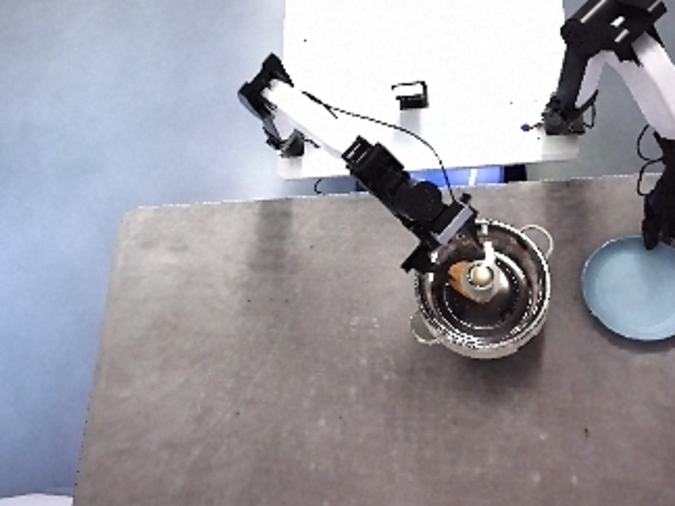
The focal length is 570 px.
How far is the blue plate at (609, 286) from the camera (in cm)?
109.1
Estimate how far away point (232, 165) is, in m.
2.321
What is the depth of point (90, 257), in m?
2.351
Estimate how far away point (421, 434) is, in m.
1.098
